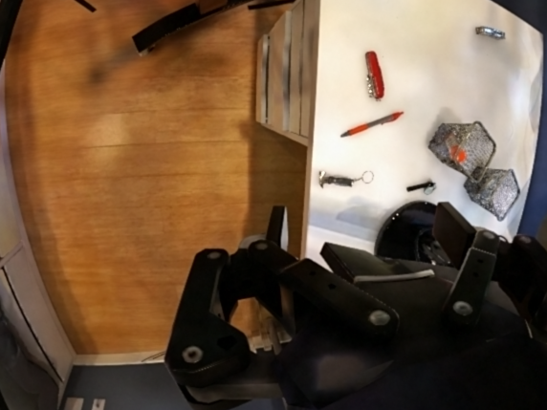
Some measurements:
| Aim at the spot at <331, 49> image vertical direction | up |
| forward reach from the jaw tips to the red pocket knife | 38.1 cm |
| the red pocket knife lateral side vs the fingertips | right |
| claw tip to the spot at <330, 165> distance | 37.2 cm |
| tool-frame planar gripper move to the spot at <489, 291> | right 27.7 cm and down 22.5 cm |
| end effector to the spot at <331, 49> axial | 37.9 cm |
